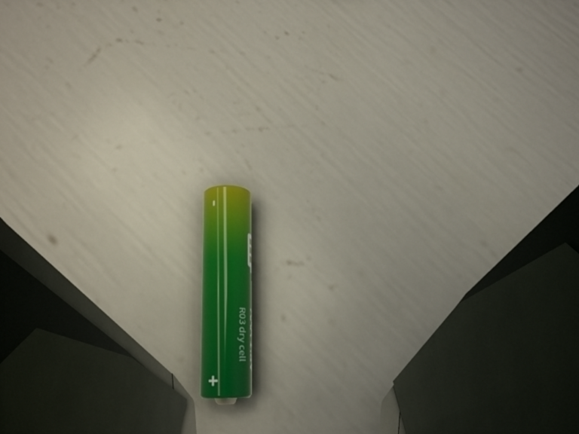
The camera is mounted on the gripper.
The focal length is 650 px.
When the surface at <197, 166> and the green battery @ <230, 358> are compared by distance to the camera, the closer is the green battery @ <230, 358>.
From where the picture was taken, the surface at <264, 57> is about 15 cm away.
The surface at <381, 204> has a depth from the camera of 15 cm.
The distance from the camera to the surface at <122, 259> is 14 cm.
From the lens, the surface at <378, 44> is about 16 cm away.
